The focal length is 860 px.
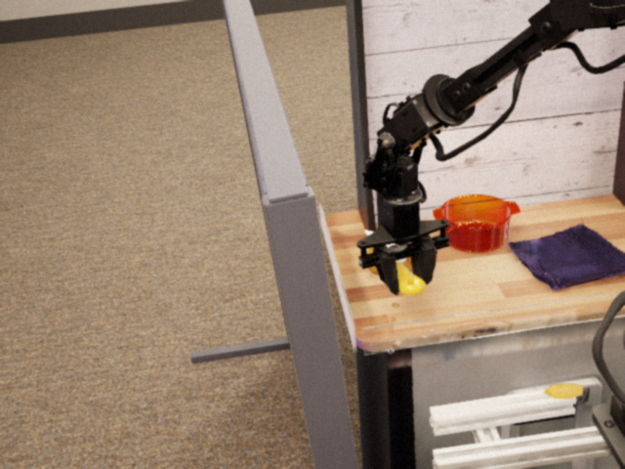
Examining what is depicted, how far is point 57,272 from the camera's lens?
2101mm

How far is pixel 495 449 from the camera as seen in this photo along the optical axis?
757 millimetres

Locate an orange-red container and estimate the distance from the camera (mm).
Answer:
[471,229], 1008 mm

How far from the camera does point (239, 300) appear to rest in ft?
6.332

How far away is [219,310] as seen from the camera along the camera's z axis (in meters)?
1.903

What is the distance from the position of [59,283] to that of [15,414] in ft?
1.516

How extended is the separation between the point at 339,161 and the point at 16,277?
3.141ft

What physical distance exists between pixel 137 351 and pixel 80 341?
13.9 cm

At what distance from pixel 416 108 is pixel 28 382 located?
1.263 meters

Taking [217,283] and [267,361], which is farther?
[217,283]

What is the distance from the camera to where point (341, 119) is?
2.788 metres

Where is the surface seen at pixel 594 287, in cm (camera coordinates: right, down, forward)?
(31.1, 5.9, 95.0)

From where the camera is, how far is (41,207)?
2.411 m

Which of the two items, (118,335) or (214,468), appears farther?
(118,335)

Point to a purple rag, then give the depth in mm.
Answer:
[579, 254], 992 mm

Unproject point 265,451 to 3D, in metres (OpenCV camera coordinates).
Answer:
(-0.083, 0.382, 1.513)

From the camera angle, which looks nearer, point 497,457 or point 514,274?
point 497,457

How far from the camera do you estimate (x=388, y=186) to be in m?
0.828

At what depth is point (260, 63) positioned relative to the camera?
93.5 cm
